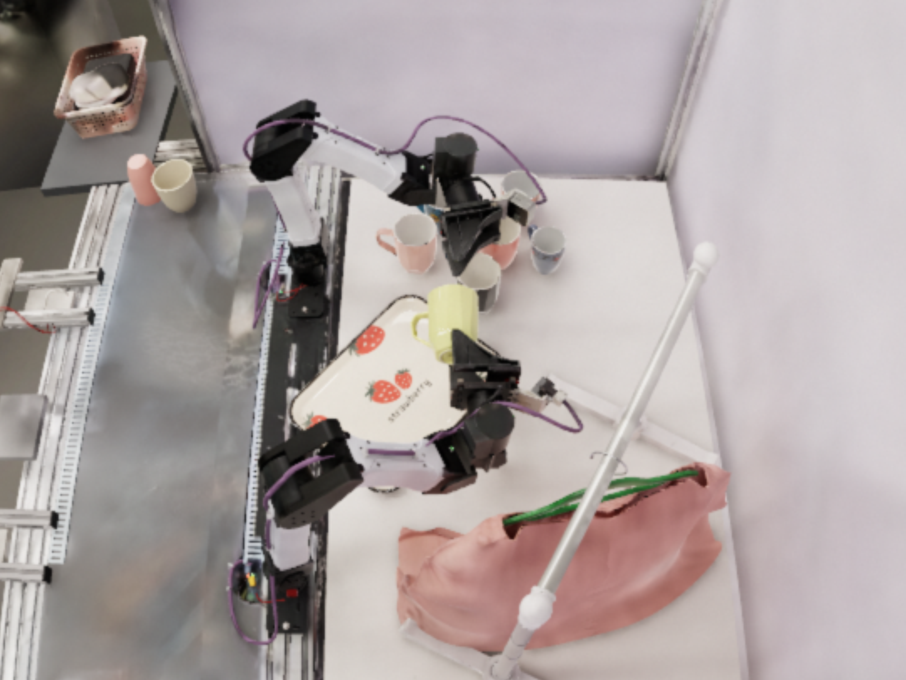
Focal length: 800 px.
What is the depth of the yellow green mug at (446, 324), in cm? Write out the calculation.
Physical size: about 11.8 cm
Edge pixels: (425, 345), (477, 294)
Size in pixels = sqrt((477 - 425)^2 + (345 - 294)^2) = 73 px
Distance from the camera = focal length * physical size / size in pixels = 800 * 11.8 / 73 = 129.3 cm
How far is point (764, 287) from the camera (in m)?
1.252
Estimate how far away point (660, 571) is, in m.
1.192
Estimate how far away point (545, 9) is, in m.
1.358
